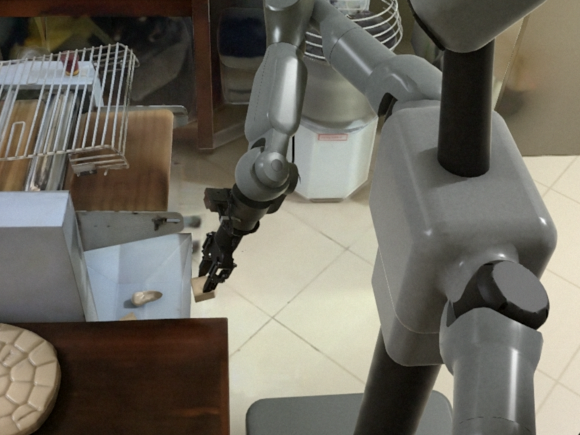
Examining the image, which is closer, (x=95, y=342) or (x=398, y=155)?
(x=398, y=155)

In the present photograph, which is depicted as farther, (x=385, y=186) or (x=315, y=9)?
(x=315, y=9)

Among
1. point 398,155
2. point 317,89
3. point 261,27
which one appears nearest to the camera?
point 398,155

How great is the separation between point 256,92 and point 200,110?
67.03 inches

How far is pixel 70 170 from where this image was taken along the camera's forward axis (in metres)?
1.686

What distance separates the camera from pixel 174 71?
9.727 ft

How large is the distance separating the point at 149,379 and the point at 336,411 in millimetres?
787

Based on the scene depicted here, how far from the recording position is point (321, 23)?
1.288 metres

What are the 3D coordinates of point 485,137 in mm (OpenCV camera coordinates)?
(261, -106, 932)

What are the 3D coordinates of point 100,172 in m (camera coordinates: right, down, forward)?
(-0.382, -0.090, 1.403)

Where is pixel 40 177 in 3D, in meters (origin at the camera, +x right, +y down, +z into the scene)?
(-0.478, -0.077, 1.329)

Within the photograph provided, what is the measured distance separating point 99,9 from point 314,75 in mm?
843

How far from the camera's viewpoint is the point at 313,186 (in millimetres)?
2806

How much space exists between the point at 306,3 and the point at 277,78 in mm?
166

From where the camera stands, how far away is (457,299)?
34.72 inches

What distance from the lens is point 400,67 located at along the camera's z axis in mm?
1147

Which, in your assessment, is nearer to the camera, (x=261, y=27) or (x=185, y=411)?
(x=185, y=411)

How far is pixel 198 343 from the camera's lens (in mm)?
1360

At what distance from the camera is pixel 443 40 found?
813mm

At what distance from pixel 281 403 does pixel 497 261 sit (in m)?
1.206

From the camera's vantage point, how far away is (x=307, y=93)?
2500 millimetres

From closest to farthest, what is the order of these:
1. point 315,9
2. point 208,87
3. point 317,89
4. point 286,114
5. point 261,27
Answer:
point 286,114, point 315,9, point 317,89, point 208,87, point 261,27

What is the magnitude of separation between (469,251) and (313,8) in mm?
629
